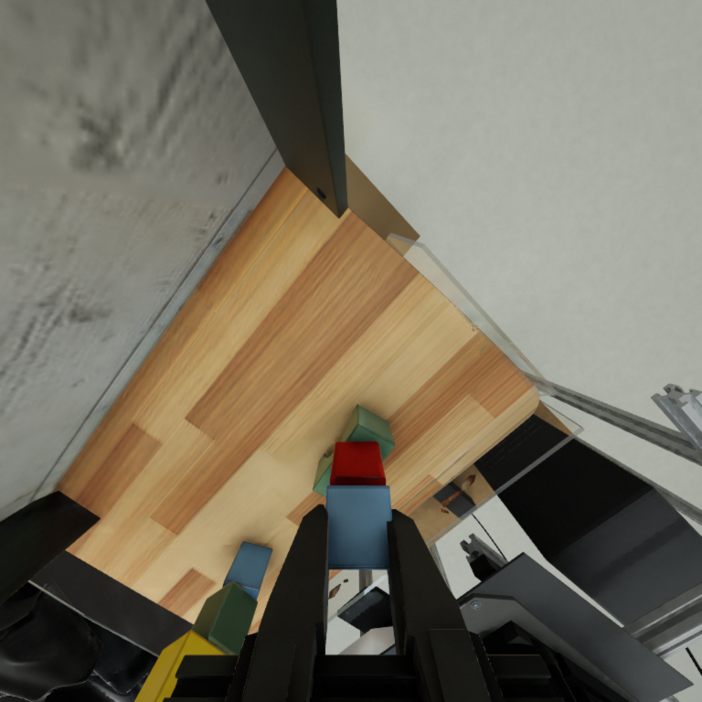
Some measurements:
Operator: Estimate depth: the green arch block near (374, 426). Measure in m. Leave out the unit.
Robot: 0.144
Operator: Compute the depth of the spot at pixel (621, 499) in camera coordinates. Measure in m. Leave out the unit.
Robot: 0.269
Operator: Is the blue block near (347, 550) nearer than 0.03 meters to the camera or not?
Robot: no
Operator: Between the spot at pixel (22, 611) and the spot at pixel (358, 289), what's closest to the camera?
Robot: spot at pixel (358, 289)
